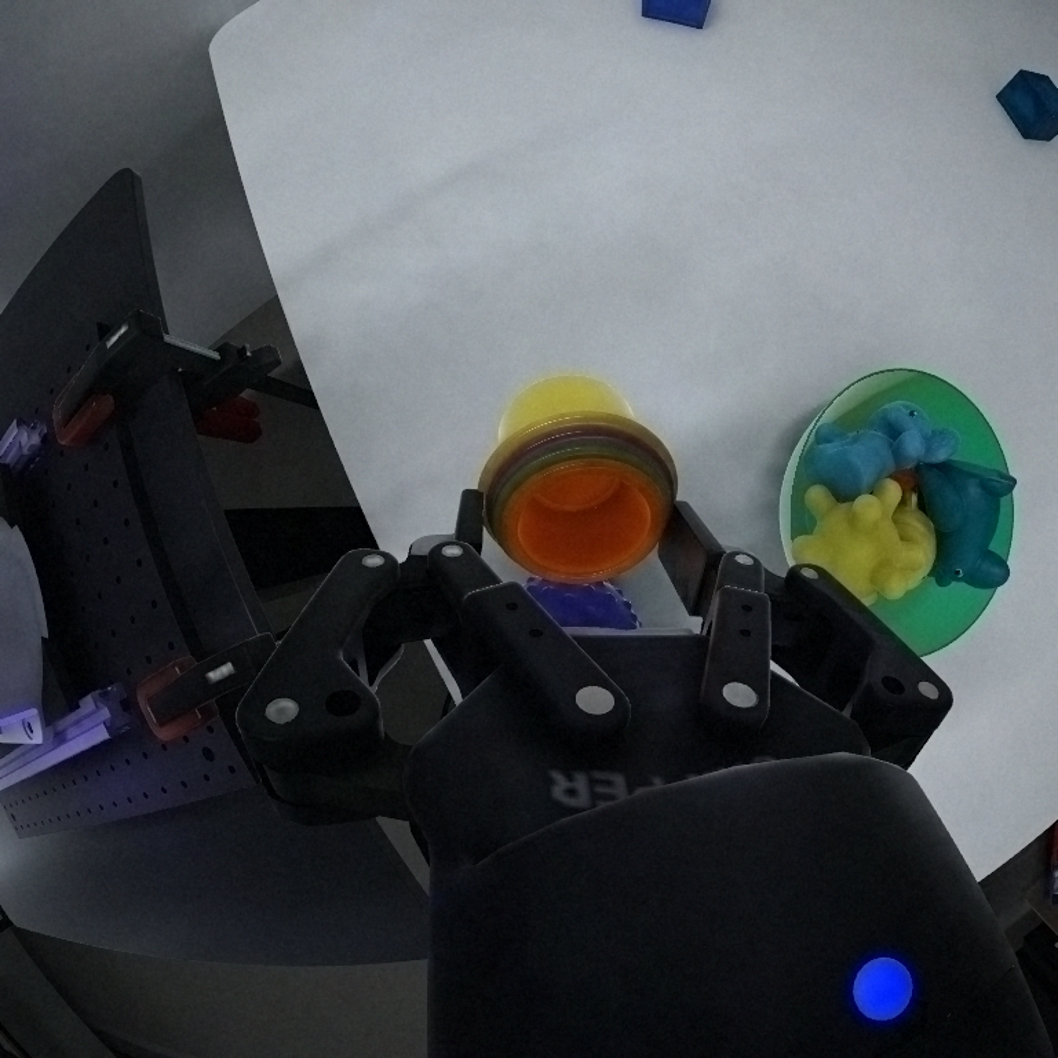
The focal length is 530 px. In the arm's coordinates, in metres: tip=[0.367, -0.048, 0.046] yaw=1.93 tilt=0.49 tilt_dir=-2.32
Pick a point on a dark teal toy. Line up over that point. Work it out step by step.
Dark teal toy: at (965, 489)
Where the gripper would land: (575, 512)
Offset right in the picture ~ 0.201 m
Offset up in the picture ~ 0.022 m
Picture right, in the arm's axes = (cos(yaw), sin(yaw)) = (cos(1.93), sin(1.93)) = (-0.352, 0.936)
Picture up, in the arm's axes = (-sin(yaw), cos(yaw)) = (-0.936, -0.352)
Move = offset right * picture right + offset up * picture up = 0.201 * (-0.352, 0.936) + 0.022 * (-0.936, -0.352) = (-0.091, 0.180) m
Target = tip + move = (0.367, -0.048) + (-0.091, 0.180) = (0.276, 0.132) m
Length of the move = sqrt((-0.091)**2 + 0.180**2) = 0.202 m
Lined up already (within 0.02 m)? 0.202 >= 0.02, so no
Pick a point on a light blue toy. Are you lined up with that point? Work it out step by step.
Light blue toy: at (834, 462)
Where the gripper would land: (575, 512)
Offset right in the picture ~ 0.125 m
Offset up in the picture ~ 0.030 m
Picture right, in the arm's axes = (cos(yaw), sin(yaw)) = (cos(1.93), sin(1.93)) = (-0.352, 0.936)
Picture up, in the arm's axes = (-sin(yaw), cos(yaw)) = (-0.936, -0.352)
Move = offset right * picture right + offset up * picture up = 0.125 * (-0.352, 0.936) + 0.030 * (-0.936, -0.352) = (-0.072, 0.106) m
Target = tip + move = (0.367, -0.048) + (-0.072, 0.106) = (0.295, 0.058) m
Length of the move = sqrt((-0.072)**2 + 0.106**2) = 0.128 m
Lined up (within 0.02 m)? 0.128 >= 0.02, so no
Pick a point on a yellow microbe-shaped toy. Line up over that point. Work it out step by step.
Yellow microbe-shaped toy: at (852, 551)
Where the gripper would land: (575, 512)
Offset right in the picture ~ 0.126 m
Offset up in the picture ~ -0.012 m
Picture right, in the arm's axes = (cos(yaw), sin(yaw)) = (cos(1.93), sin(1.93)) = (-0.352, 0.936)
Picture up, in the arm's axes = (-sin(yaw), cos(yaw)) = (-0.936, -0.352)
Move = offset right * picture right + offset up * picture up = 0.126 * (-0.352, 0.936) + (-0.012) * (-0.936, -0.352) = (-0.033, 0.122) m
Target = tip + move = (0.367, -0.048) + (-0.033, 0.122) = (0.334, 0.074) m
Length of the move = sqrt((-0.033)**2 + 0.122**2) = 0.126 m
Lined up already (within 0.02 m)? 0.126 >= 0.02, so no
